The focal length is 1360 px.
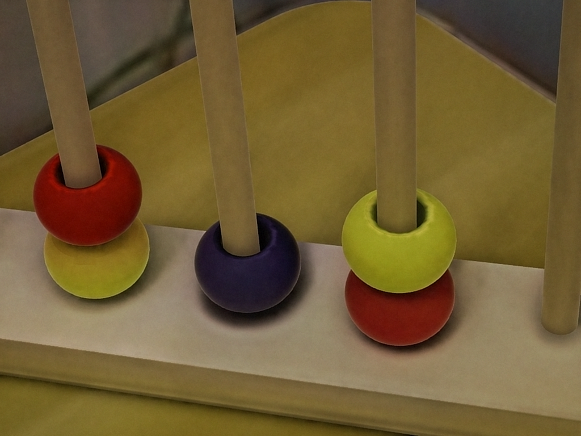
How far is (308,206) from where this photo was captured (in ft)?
1.37

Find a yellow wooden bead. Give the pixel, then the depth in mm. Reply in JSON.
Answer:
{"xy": [375, 260], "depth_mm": 329}

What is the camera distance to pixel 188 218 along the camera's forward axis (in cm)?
41.7

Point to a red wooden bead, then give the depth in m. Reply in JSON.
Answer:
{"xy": [121, 205], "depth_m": 0.349}

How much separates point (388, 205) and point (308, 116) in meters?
0.13

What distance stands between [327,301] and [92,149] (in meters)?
0.07

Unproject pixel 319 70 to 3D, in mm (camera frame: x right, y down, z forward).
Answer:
(10, -50, 465)

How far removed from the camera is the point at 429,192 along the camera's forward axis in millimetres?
419

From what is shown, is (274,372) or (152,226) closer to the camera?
(274,372)

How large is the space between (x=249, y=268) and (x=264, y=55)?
139 mm

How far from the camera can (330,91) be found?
45.6cm

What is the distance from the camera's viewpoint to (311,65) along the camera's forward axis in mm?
467

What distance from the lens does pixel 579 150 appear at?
307 millimetres

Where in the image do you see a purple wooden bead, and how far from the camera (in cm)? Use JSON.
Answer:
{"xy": [241, 275], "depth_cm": 35.2}

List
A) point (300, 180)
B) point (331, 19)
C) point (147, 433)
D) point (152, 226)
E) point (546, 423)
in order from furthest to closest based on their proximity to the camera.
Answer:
point (331, 19), point (300, 180), point (152, 226), point (147, 433), point (546, 423)

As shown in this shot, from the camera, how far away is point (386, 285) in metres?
0.33

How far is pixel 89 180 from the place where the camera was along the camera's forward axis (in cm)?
35.0

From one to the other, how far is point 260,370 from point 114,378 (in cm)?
4.2

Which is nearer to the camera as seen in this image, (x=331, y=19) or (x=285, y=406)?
(x=285, y=406)

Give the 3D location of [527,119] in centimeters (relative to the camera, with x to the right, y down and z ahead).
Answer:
(7.6, -3.2, 44.1)
